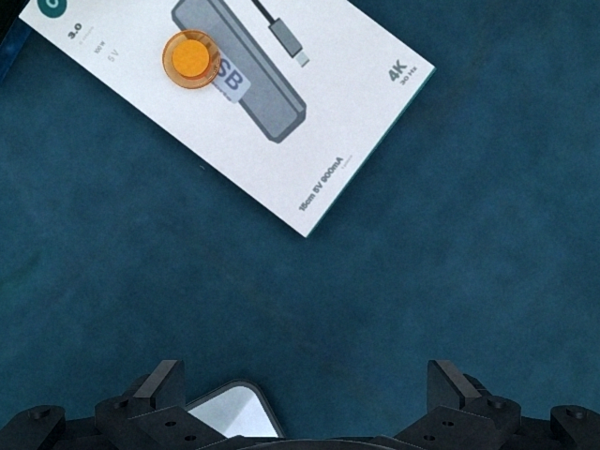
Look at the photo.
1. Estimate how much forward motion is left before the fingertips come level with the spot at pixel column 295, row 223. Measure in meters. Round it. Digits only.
0.08
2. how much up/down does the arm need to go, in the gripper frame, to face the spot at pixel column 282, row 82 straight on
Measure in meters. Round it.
0.13 up
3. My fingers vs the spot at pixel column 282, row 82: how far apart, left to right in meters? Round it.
0.01 to the left
